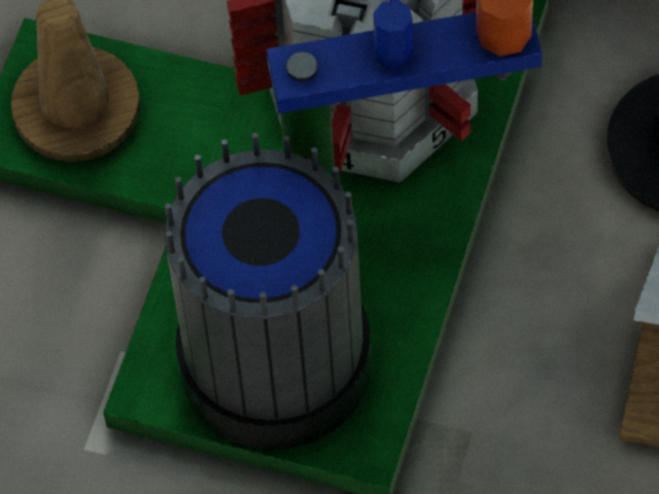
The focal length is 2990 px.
Relative to the camera, the surface at (113, 156) sits at a depth of 4.3 ft.
Relative to the camera, the surface at (471, 258) sits at a depth of 4.2 ft.
The distance of the surface at (434, 411) from the model machine @ (336, 379) is about 0.2 ft.
Seen from the camera, the surface at (104, 128) lies at a depth of 4.3 ft.
